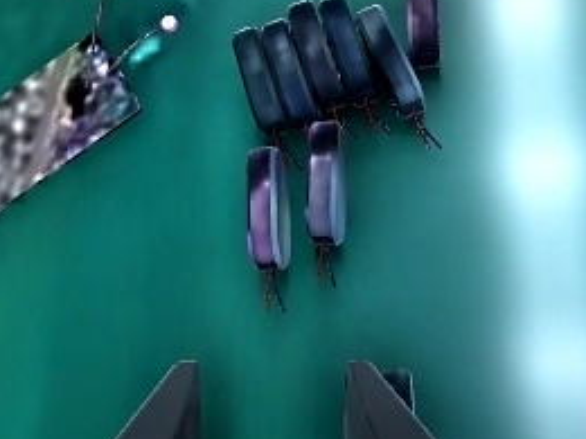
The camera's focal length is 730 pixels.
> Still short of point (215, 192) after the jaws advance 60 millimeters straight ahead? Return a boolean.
false
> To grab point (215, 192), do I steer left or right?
left
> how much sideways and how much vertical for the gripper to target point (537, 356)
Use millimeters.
41 millimeters right, 1 millimeter up
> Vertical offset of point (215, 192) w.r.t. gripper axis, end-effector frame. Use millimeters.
13 millimeters up
